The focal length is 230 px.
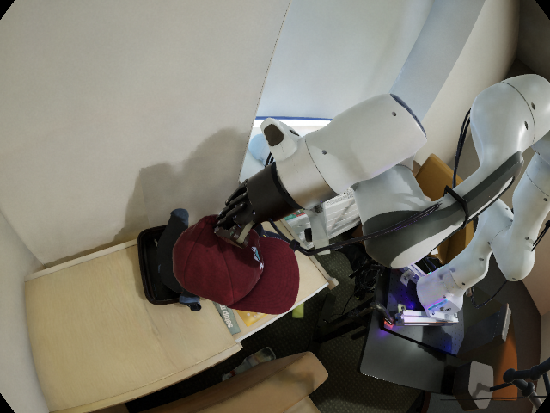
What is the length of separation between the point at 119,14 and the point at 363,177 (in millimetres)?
486

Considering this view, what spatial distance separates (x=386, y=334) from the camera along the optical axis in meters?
0.574

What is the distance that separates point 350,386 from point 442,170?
1701mm

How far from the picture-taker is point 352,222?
1.592 m

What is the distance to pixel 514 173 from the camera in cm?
16.7

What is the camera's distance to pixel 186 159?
0.592 m

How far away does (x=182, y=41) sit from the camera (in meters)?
0.350

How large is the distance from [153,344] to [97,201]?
1.323 ft

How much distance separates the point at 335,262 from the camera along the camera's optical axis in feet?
5.431

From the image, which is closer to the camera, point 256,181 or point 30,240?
point 256,181

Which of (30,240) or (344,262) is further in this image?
(344,262)

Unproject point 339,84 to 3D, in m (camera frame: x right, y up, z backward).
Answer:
(0.369, 0.692, -1.141)

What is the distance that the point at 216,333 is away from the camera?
48.1 centimetres

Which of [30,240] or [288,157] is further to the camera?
[30,240]

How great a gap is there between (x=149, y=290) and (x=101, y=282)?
0.153m

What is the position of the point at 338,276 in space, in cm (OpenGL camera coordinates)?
(46.1, -51.2, -157.6)

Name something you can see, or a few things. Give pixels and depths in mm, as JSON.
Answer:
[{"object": "maroon cap", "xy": [256, 269], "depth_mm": 415}]

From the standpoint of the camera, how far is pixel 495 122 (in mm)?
181
